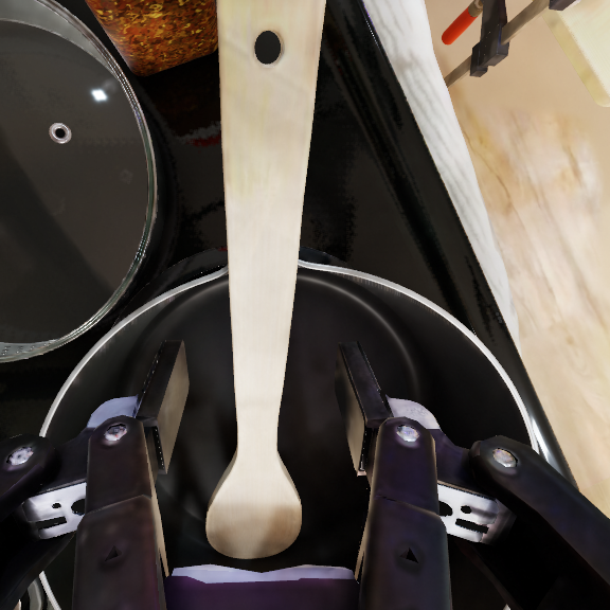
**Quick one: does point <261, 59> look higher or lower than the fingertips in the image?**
higher

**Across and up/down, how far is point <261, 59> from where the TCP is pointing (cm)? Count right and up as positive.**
(0.1, 11.0)

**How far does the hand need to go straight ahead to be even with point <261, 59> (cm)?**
15.6

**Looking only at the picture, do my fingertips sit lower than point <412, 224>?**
yes

